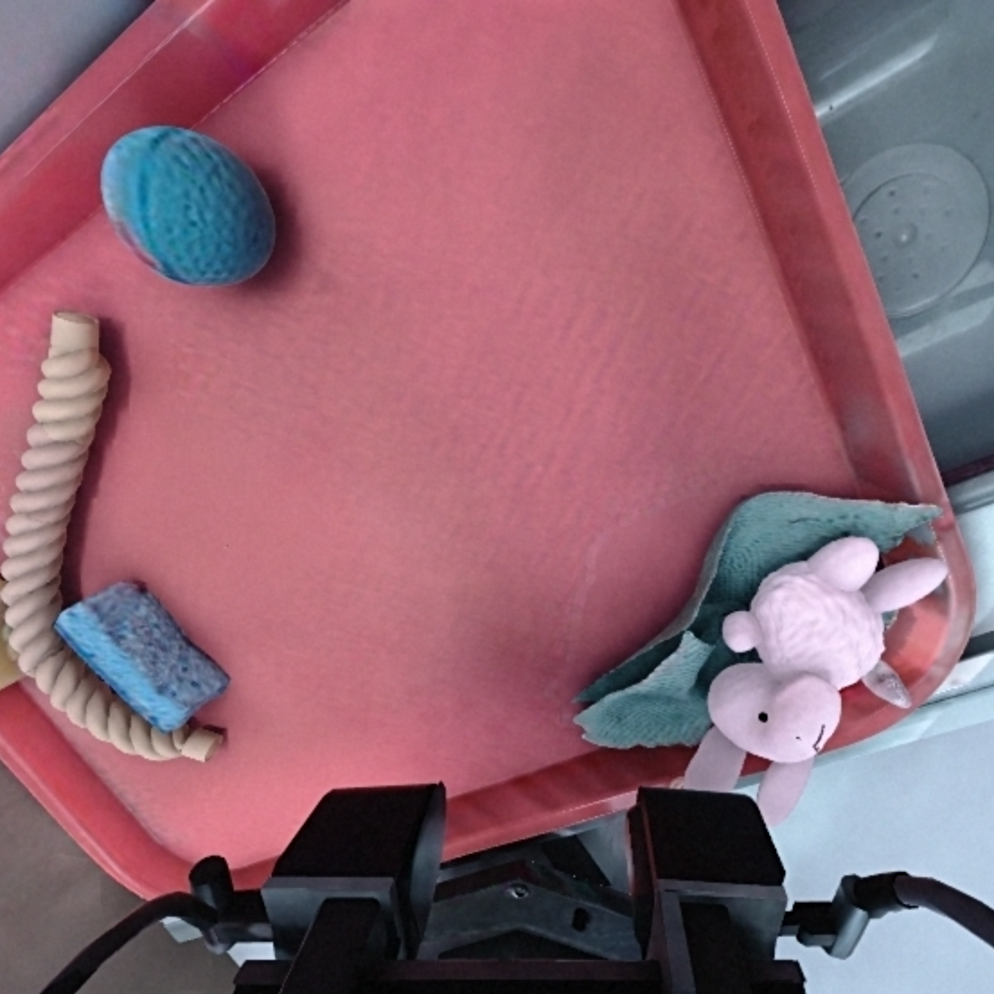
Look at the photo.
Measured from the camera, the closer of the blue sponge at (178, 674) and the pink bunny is the pink bunny.
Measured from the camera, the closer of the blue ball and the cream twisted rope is the blue ball.
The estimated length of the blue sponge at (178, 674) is 6.3 cm.
